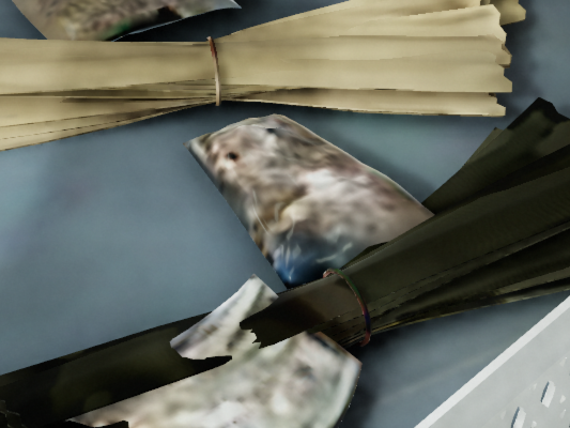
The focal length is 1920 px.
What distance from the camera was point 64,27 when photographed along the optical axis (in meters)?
0.662

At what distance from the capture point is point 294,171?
1.929 ft

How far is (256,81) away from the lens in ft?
2.092

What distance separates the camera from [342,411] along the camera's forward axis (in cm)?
52.0

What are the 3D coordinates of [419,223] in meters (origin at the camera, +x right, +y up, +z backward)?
(0.041, -0.003, -0.576)

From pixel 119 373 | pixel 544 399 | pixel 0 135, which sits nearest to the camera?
pixel 544 399

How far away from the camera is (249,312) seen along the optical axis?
538mm

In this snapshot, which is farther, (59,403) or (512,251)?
(512,251)

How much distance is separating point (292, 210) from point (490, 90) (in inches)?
3.56

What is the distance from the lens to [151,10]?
66.8cm

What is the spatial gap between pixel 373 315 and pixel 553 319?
88 mm

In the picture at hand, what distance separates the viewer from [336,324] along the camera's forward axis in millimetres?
542

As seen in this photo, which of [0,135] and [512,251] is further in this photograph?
[0,135]

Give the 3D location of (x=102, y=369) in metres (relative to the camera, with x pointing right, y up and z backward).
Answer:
(-0.050, -0.042, -0.521)

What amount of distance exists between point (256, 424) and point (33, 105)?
17.1cm

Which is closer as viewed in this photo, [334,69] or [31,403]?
[31,403]

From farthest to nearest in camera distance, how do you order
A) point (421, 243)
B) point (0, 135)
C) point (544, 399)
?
1. point (0, 135)
2. point (421, 243)
3. point (544, 399)

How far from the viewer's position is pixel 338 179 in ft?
1.918

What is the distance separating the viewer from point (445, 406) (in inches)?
17.53

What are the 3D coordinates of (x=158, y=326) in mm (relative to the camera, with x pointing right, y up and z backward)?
(-36, -32, -540)

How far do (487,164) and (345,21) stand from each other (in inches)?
3.38

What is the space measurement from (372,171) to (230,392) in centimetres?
10.4

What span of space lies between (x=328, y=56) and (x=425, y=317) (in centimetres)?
12.3
